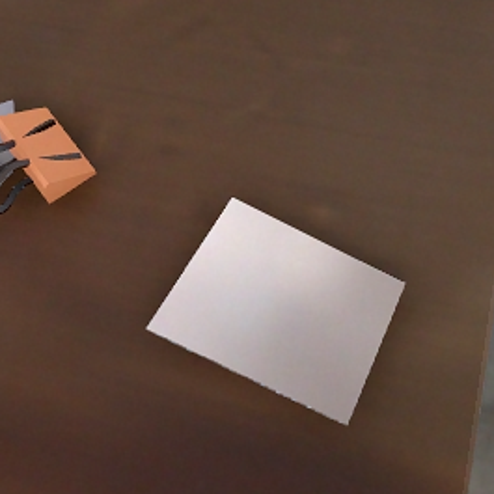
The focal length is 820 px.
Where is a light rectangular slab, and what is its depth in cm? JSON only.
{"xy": [235, 288], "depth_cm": 16.0}
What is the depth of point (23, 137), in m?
0.171
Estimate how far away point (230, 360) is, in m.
0.156
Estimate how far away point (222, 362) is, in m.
0.156
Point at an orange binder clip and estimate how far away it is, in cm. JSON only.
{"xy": [60, 164], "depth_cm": 17.1}
